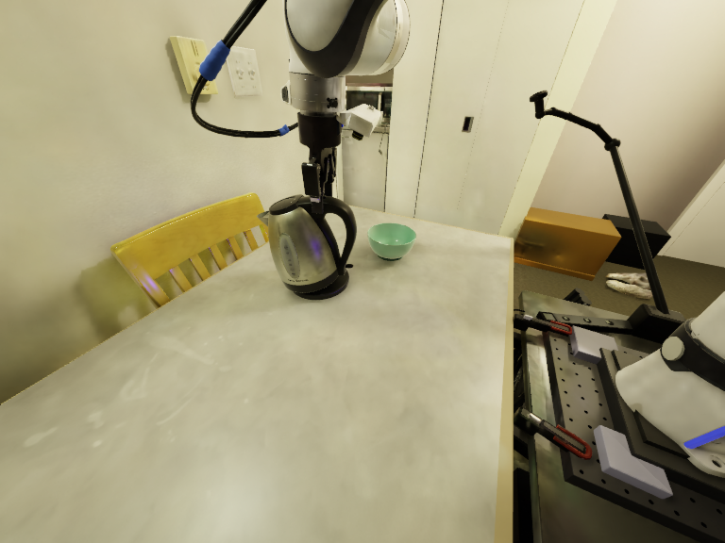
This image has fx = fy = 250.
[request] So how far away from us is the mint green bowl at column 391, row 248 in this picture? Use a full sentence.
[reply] Looking through the camera, the mint green bowl at column 391, row 248 is about 0.715 m away.
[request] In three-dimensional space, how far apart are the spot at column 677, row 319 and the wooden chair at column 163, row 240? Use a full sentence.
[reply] The segment joining the spot at column 677, row 319 and the wooden chair at column 163, row 240 has a length of 1.180 m.
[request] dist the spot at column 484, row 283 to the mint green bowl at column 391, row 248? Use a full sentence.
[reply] A string stretched from the spot at column 484, row 283 to the mint green bowl at column 391, row 248 would measure 0.273 m.
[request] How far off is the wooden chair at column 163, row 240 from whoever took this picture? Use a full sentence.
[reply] From where the picture was taken, the wooden chair at column 163, row 240 is about 0.636 m away.
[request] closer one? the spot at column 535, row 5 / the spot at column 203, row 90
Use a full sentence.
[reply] From the camera's viewpoint, the closer of the spot at column 535, row 5 and the spot at column 203, row 90 is the spot at column 203, row 90.
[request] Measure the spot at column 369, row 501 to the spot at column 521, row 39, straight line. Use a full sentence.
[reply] The real-world distance between the spot at column 369, row 501 and the spot at column 521, row 39 is approximately 2.290 m.
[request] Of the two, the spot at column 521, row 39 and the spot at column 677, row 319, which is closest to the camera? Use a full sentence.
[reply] Out of the spot at column 521, row 39 and the spot at column 677, row 319, closest to the camera is the spot at column 677, row 319.
